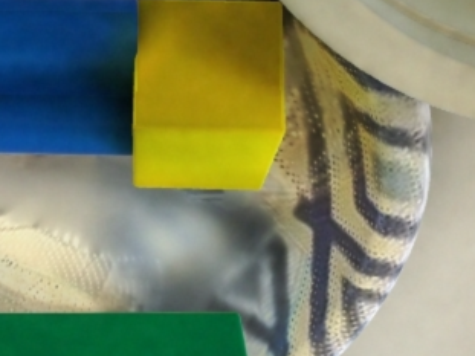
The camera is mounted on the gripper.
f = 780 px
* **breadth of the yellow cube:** 3.0cm
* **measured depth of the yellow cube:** 15.1cm
